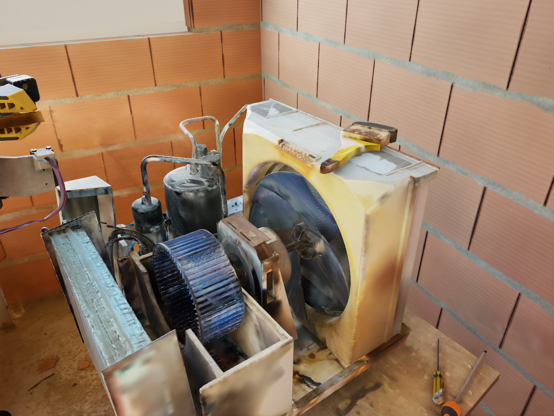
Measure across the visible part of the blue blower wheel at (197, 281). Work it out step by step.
True span ≈ 16.6 cm
Edges: (181, 236), (218, 337)
Apparent span = √((218 − 181)² + (337 − 236)²) = 108 px
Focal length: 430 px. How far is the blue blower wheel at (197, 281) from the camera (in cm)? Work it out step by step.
Distance from the camera = focal length × true span ÷ apparent span = 430 × 16.6 ÷ 108 = 66.1 cm
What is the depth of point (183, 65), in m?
1.772
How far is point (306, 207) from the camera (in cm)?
74.8
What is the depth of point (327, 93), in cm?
152.3
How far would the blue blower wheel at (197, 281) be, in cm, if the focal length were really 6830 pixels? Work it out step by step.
Distance from the camera = focal length × true span ÷ apparent span = 6830 × 16.6 ÷ 108 = 1049.8 cm
